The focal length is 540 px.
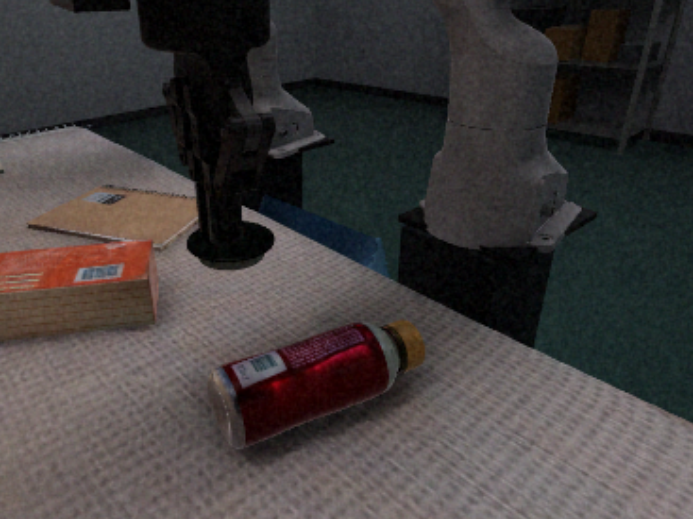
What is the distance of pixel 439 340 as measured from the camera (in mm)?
499

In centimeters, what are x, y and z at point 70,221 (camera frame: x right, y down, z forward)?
(-37.2, -5.0, 68.1)

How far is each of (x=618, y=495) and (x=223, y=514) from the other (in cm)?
24.6

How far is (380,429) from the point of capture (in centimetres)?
40.1

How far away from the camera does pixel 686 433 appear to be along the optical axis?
417 mm

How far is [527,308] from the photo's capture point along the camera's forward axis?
2.440 feet

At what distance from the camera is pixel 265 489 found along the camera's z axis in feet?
1.144

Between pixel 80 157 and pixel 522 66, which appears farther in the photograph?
pixel 80 157

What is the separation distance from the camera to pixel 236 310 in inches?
20.75

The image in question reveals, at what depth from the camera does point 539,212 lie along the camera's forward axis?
0.668 meters

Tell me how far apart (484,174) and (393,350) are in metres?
0.300

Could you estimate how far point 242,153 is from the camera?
29.1 centimetres

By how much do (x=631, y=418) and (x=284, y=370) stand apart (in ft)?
0.850

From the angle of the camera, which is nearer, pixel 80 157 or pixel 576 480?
pixel 576 480

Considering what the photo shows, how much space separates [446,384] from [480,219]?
26.0 cm

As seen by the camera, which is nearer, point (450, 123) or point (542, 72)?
point (542, 72)

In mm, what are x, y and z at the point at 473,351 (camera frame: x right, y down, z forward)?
(106, 79, 487)
